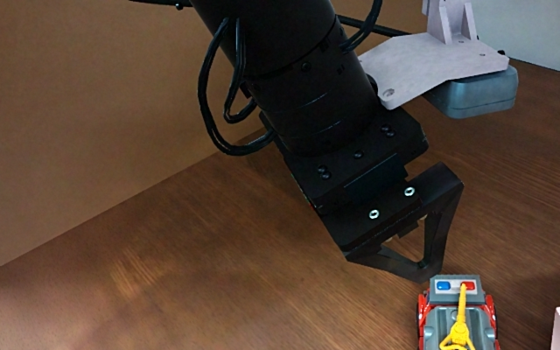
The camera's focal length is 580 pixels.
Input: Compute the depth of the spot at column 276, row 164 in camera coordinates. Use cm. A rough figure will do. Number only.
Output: 73
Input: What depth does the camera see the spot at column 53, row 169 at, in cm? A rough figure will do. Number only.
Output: 66
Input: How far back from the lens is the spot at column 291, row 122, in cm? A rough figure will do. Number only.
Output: 29
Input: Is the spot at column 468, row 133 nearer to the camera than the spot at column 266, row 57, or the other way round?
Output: spot at column 266, row 57
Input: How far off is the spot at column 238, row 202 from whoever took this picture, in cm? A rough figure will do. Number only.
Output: 68
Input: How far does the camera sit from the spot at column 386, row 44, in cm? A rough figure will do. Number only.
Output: 33
